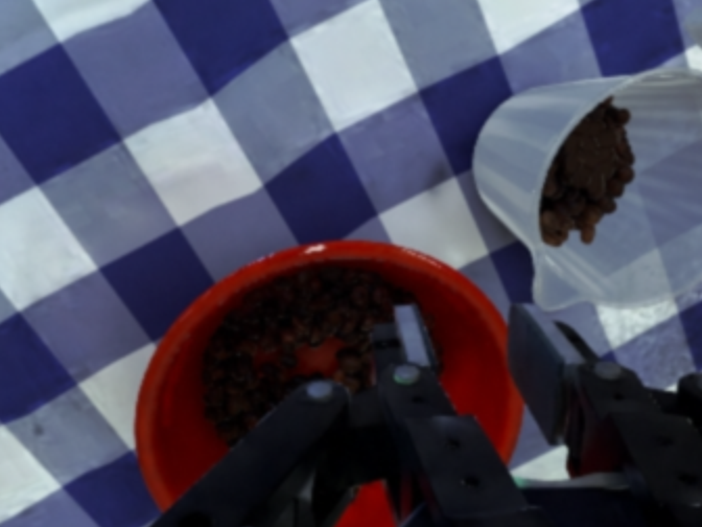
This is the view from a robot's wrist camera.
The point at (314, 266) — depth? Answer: The point at (314, 266) sits about 10.4 inches away.
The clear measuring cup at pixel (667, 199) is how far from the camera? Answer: It's 9.6 inches away.
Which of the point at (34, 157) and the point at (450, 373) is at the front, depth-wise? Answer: The point at (34, 157) is nearer.
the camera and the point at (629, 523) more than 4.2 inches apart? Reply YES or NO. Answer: NO
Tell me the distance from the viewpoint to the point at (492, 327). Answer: The camera is 9.6 inches from the point at (492, 327).
